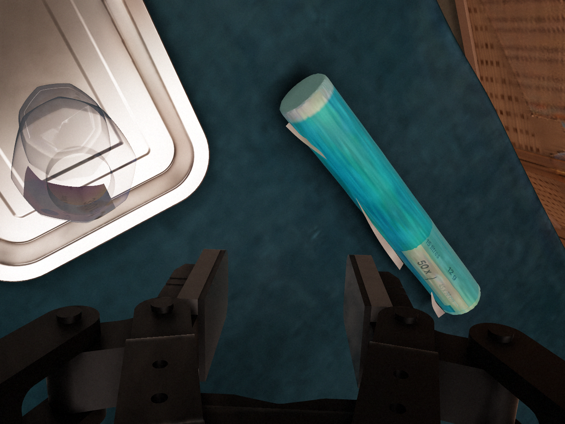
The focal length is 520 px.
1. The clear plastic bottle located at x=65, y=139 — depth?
23.1 centimetres.
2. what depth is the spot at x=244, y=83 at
42.4 centimetres.
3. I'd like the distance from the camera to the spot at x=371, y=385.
8.2 centimetres.
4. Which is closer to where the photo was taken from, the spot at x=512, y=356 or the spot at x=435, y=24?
The spot at x=512, y=356.
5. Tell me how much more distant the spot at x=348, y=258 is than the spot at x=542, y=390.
6.4 centimetres.
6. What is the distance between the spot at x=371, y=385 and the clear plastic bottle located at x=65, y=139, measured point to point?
19.4 centimetres.
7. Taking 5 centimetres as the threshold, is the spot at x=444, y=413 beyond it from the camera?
Yes.
